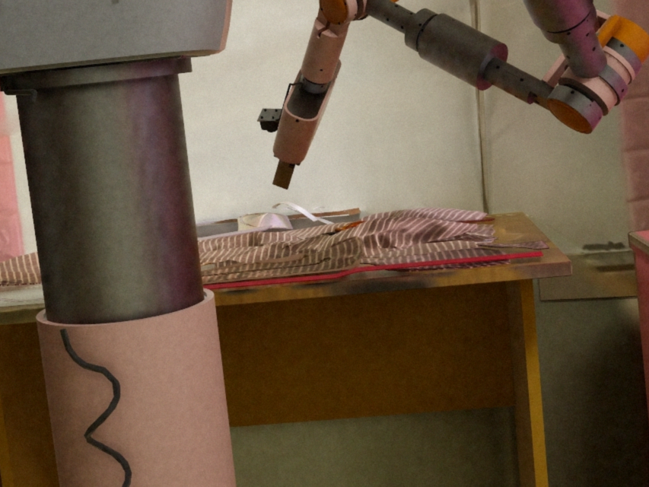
Operator: Is the long red strip @ (x=462, y=259) set back farther from the camera than the surface at (x=557, y=291)? Answer yes or no.
Robot: No.
Operator: From the camera, how far is the surface at (x=106, y=46)?
Robot: Approx. 1.05 metres.
Operator: Tell me if the surface at (x=592, y=105) is beyond 0.55 metres from the camera. Answer yes or no.
Robot: Yes.
Operator: Find the depth of the surface at (x=268, y=423).
Robot: Approx. 1.93 metres.
Operator: Depth estimate for the surface at (x=497, y=348), please.
Robot: Approx. 1.88 metres.
